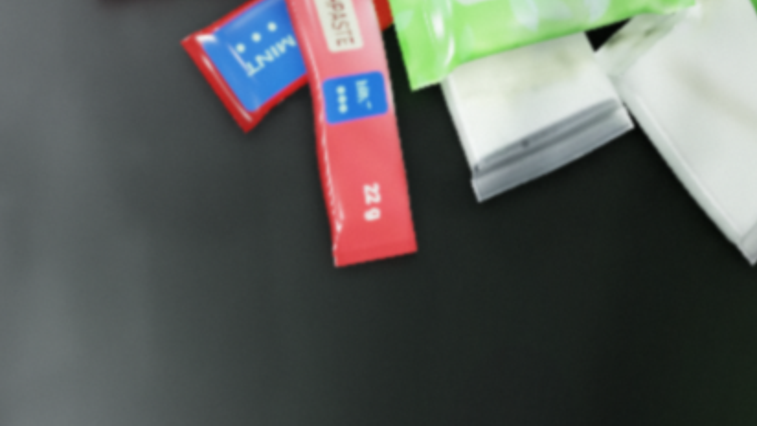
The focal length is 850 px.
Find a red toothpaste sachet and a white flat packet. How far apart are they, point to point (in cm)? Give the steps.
Red toothpaste sachet: at (361, 125), depth: about 37.2 cm
White flat packet: at (515, 100), depth: about 38.5 cm
Gap in the image plane: about 7.3 cm
Depth gap = 38.5 - 37.2 = 1.3 cm
Total distance = sqrt(gap in the image plane^2 + depth gap^2) = sqrt(7.3^2 + 1.3^2) = 7.4 cm
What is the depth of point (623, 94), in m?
0.396
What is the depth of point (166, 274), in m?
0.363
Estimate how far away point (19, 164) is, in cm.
35.4
